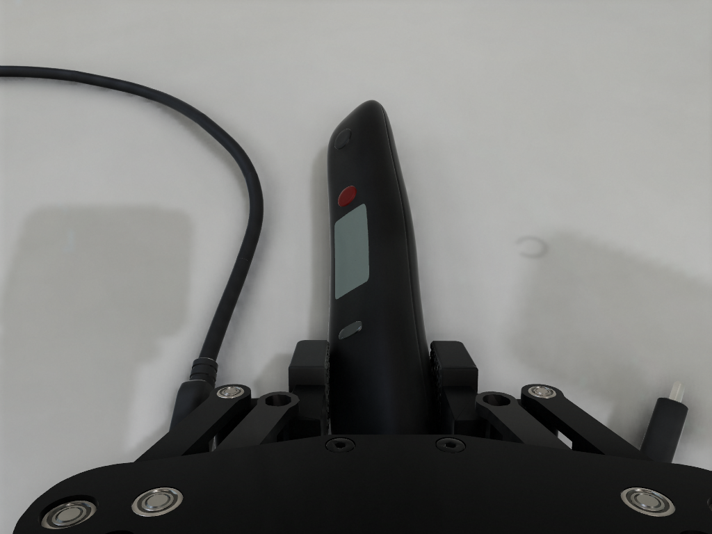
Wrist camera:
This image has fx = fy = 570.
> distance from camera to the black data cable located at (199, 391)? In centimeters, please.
around 13.5 cm
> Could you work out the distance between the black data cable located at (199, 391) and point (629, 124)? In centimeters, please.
around 18.6 cm
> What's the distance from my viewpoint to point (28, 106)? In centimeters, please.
around 22.9 cm
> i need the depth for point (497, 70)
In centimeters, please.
around 24.5 cm
